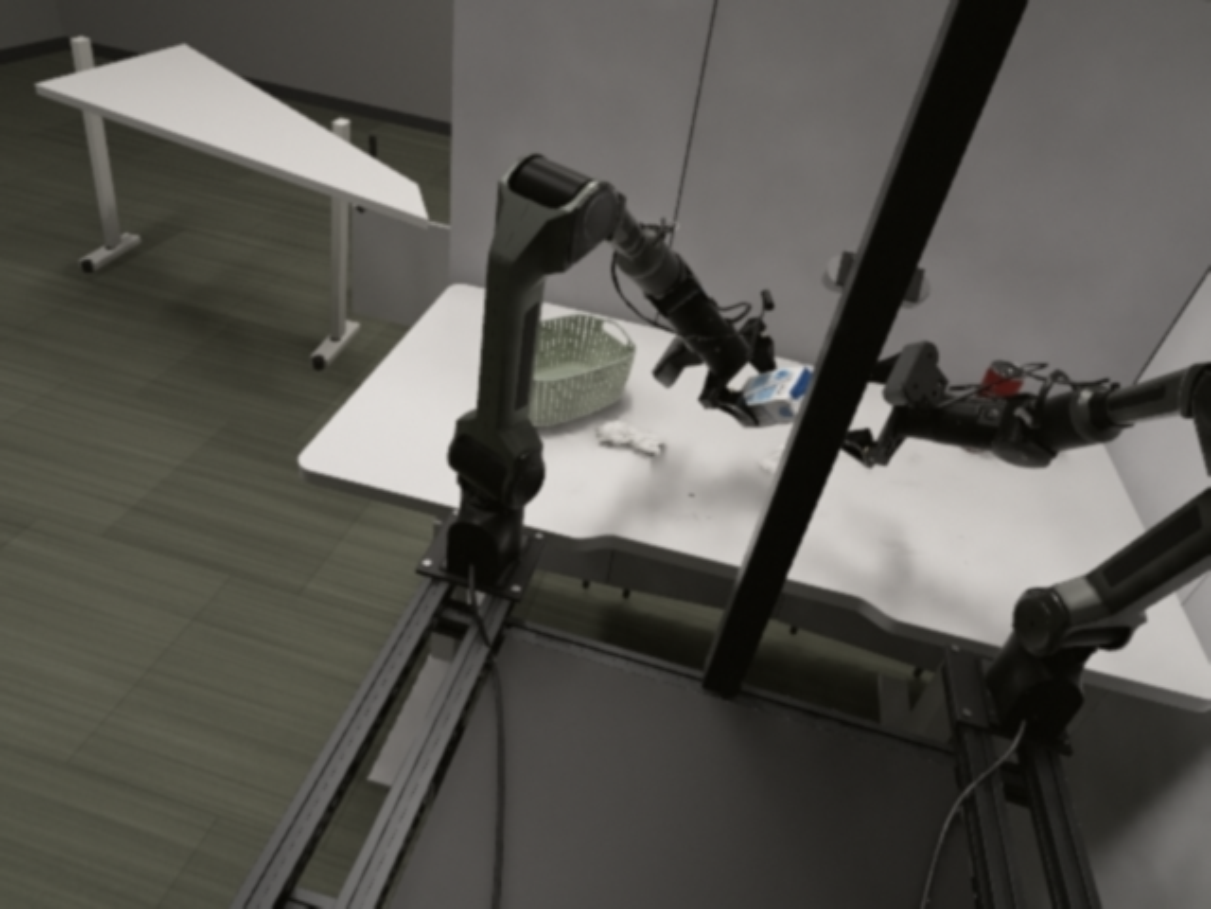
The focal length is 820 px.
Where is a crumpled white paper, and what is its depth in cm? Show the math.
Position in the image: (649, 449)
Edges: (596, 427), (660, 446)
Size in pixels = √((660 − 596)² + (446 − 427)²) = 67 px
Actual size ≈ 9.8 cm
Distance = focal length × actual size ÷ size in pixels = 820 × 9.8 ÷ 67 = 119.9 cm
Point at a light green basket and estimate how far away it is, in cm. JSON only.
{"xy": [574, 391], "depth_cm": 119.0}
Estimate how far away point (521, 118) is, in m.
1.353
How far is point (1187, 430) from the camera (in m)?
1.220
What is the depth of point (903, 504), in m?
1.196
